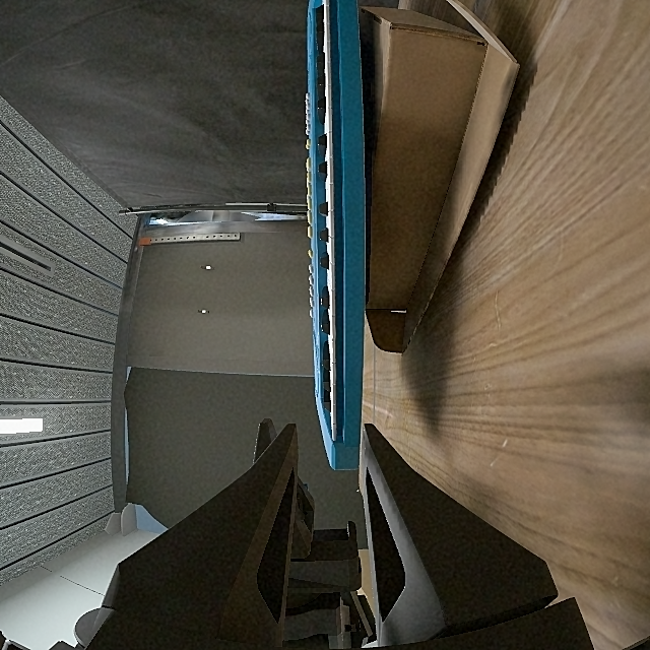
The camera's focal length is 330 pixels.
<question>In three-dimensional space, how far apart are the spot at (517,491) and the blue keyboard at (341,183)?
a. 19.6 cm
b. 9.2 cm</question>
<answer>a. 19.6 cm</answer>
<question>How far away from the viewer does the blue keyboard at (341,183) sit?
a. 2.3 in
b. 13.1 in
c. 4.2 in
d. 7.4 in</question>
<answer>d. 7.4 in</answer>
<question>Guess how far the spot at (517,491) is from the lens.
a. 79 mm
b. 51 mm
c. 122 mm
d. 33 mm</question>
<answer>c. 122 mm</answer>
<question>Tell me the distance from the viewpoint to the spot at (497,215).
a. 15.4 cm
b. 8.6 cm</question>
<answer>a. 15.4 cm</answer>
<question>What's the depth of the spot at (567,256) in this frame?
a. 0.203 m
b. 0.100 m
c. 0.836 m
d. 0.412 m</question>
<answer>b. 0.100 m</answer>
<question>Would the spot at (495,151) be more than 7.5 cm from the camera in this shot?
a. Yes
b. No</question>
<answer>a. Yes</answer>
